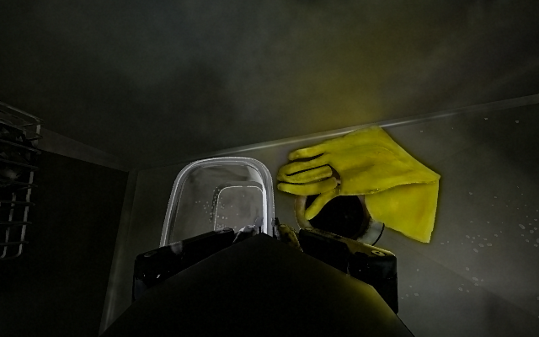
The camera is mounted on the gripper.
**What's the approach distance from the fingertips to the yellow glove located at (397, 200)?
[A] 4.9 cm
[B] 10.1 cm**
A

**For alignment with the yellow glove, how should the TCP move sideways and vertically in the tool frame?
[A] left by 17.7 cm, then up by 2.1 cm
[B] right by 17.7 cm, then down by 2.1 cm
[C] right by 17.7 cm, then up by 2.1 cm
[D] left by 17.7 cm, then down by 2.1 cm**
C

